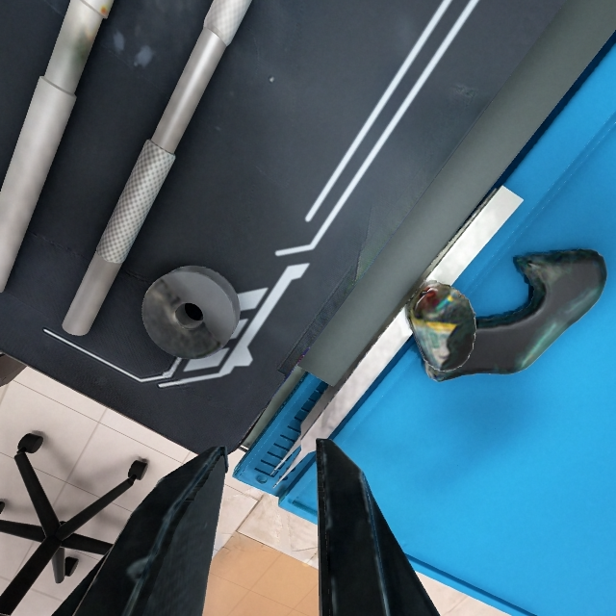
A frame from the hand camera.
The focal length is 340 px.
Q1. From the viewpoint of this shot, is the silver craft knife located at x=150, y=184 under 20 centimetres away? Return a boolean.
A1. True

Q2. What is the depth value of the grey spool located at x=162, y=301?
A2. 10.6 centimetres

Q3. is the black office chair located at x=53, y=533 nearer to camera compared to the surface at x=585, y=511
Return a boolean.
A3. False

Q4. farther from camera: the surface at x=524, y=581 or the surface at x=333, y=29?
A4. The surface at x=524, y=581

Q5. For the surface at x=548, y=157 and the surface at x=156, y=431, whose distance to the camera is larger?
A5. The surface at x=156, y=431

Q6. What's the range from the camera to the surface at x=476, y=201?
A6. 10.9 centimetres

